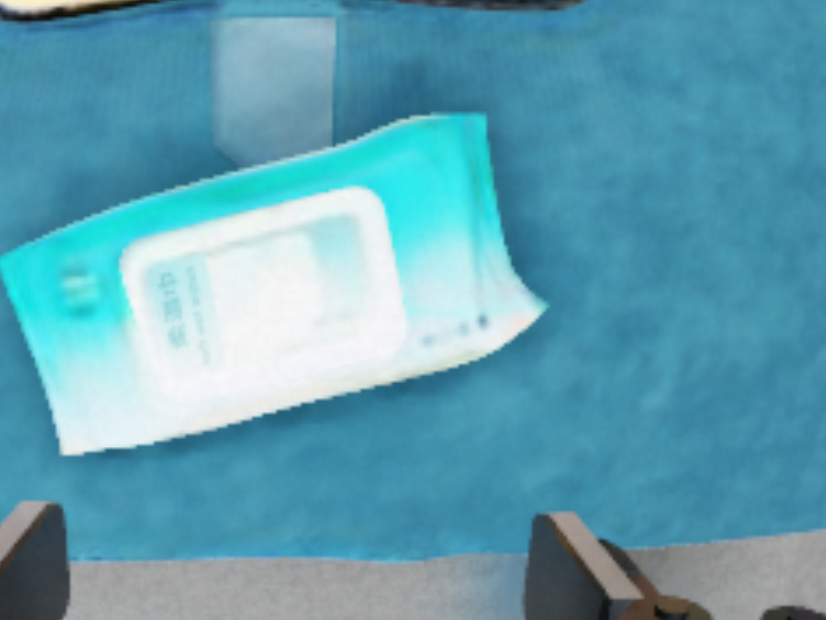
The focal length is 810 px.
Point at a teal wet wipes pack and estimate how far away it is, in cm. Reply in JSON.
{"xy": [267, 243], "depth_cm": 30.2}
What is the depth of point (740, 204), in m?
0.349
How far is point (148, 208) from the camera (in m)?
0.311
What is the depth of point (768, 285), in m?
0.357
